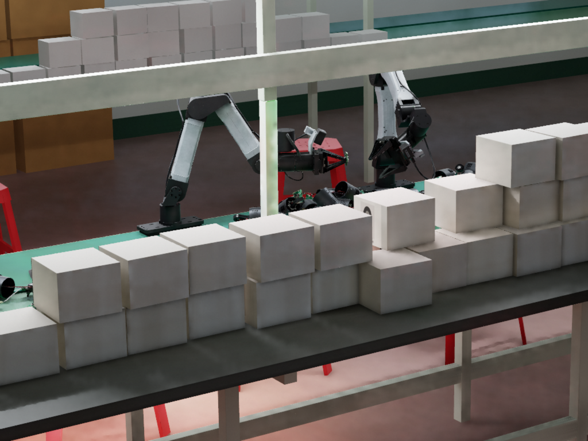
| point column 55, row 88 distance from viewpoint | 3.96 m |
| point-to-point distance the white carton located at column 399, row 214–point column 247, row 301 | 0.48 m |
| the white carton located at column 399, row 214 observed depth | 3.95 m |
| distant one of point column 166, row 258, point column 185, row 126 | point column 185, row 126 |
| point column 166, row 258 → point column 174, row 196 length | 1.02 m |
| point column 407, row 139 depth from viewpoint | 4.67 m |
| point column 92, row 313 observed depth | 3.47 m |
